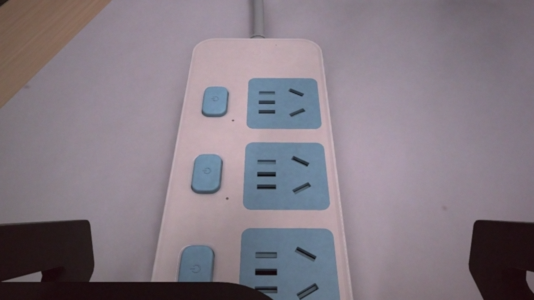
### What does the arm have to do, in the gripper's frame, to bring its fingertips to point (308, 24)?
2.5 cm right; 6.6 cm up; 19.7 cm forward

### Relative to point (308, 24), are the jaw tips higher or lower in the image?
Lower

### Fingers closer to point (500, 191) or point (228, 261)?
Point (228, 261)

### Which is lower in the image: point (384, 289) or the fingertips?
Point (384, 289)

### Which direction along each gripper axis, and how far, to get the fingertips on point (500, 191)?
10.9 cm right; 1.7 cm down; 9.0 cm forward

